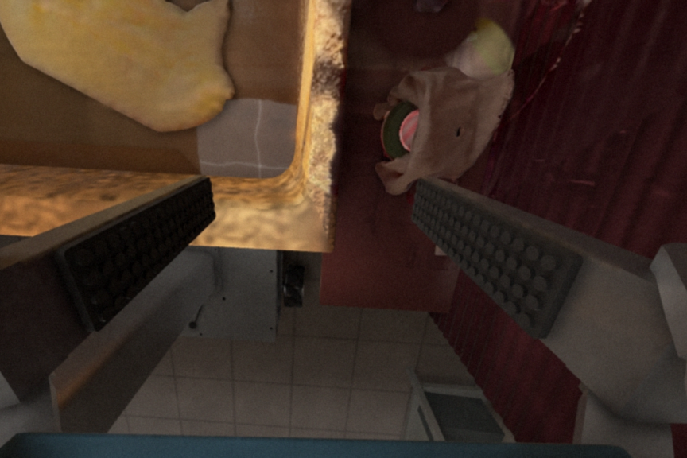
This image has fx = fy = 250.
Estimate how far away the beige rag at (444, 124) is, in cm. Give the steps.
Actual size ≈ 14.6 cm
Edges: (443, 66), (446, 178)
Size in the image = √((446 − 443)² + (178 − 66)²) = 112 px
Distance = focal length × actual size / size in the image = 250 × 14.6 / 112 = 32.6 cm
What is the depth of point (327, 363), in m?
1.351
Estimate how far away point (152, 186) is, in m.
0.280
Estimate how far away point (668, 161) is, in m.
0.190
